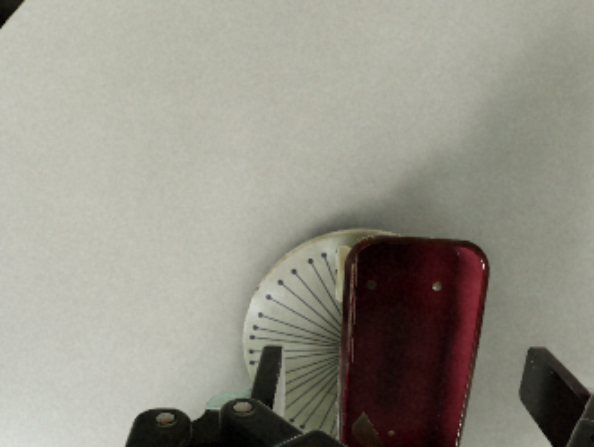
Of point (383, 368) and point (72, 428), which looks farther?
point (72, 428)

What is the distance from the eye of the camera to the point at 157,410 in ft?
0.347

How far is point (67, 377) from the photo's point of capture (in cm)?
21.8

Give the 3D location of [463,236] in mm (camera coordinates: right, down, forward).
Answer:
(72, 4, 198)

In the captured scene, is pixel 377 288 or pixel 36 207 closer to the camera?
pixel 377 288

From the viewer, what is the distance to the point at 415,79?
0.613 feet

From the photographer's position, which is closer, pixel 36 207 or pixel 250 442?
pixel 250 442

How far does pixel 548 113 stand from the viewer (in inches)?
7.34

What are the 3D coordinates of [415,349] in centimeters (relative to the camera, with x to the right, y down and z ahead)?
(4.5, 4.7, 17.3)

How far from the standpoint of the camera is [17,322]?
0.699ft

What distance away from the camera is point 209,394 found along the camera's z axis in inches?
8.53

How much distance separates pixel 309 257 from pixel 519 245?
3.72 inches

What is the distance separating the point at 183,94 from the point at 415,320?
0.425 ft

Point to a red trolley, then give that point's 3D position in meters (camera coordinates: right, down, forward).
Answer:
[386,334], at (0.033, 0.041, 0.172)

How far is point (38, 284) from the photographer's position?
20.9 cm

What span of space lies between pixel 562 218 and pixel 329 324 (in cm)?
11.7

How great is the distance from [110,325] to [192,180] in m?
0.080

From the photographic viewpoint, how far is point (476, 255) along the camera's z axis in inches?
5.85
